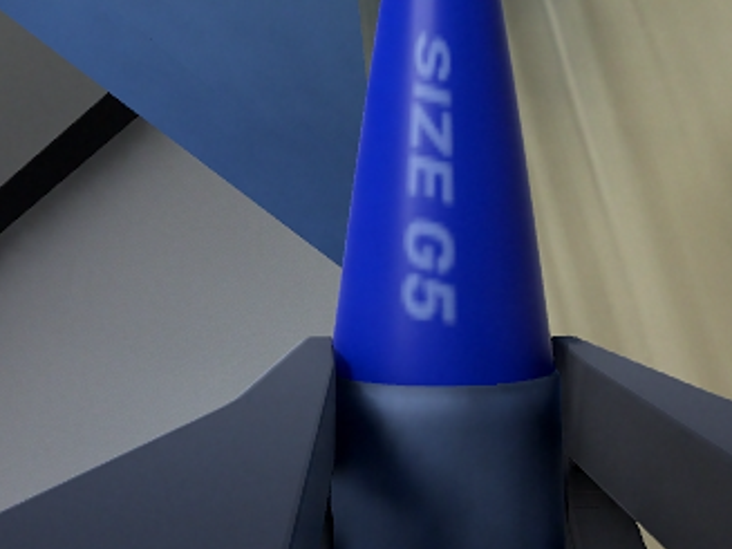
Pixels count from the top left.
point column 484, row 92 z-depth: 4.6in
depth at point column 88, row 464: 80.0in
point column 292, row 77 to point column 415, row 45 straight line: 20.8in
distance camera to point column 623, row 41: 16.0in
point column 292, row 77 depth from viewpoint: 25.1in
